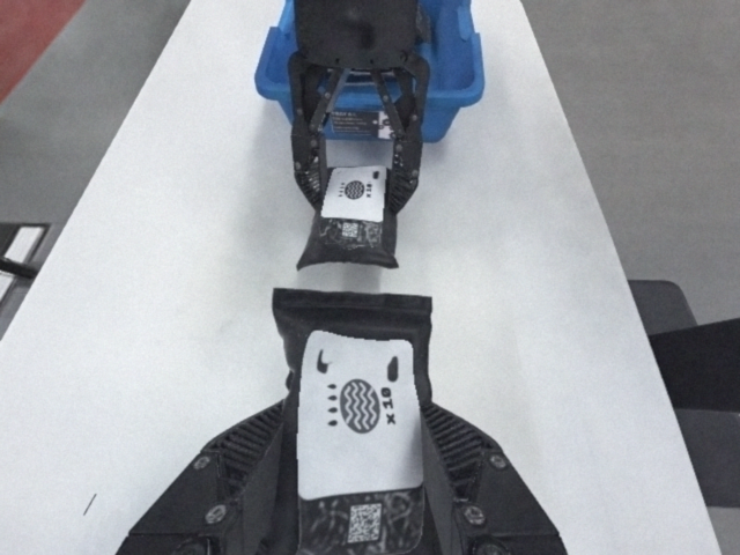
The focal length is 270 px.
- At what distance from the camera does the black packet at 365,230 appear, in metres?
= 0.233
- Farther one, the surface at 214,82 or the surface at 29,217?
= surface at 29,217
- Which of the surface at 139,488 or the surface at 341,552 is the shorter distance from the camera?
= surface at 341,552
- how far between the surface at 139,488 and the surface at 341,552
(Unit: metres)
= 0.208
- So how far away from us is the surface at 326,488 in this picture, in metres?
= 0.101
